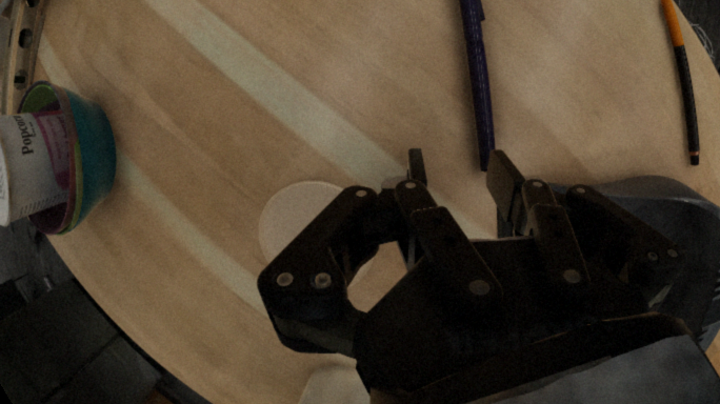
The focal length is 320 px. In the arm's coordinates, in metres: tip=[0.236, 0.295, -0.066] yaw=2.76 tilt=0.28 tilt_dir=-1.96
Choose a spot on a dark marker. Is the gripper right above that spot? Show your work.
Dark marker: at (479, 95)
Going straight down, the gripper lands at: (446, 157)
Gap right in the image ≈ 0.017 m
Gap up in the image ≈ 0.039 m
Image right, in the arm's axes = (cos(yaw), sin(yaw)) = (cos(2.76), sin(2.76)) = (-0.928, 0.372)
Image up, in the arm's axes = (-sin(yaw), cos(yaw)) = (-0.372, -0.928)
Move = gap right × image right + gap up × image up = 0.017 × (-0.928, 0.372) + 0.039 × (-0.372, -0.928) = (-0.030, -0.030) m
Goal = tip + move = (0.236, 0.295) + (-0.030, -0.030) = (0.206, 0.265) m
Distance to move = √((-0.030)² + (-0.030)²) = 0.042 m
Lined up (within 0.02 m)? 0.042 ≥ 0.02, so no
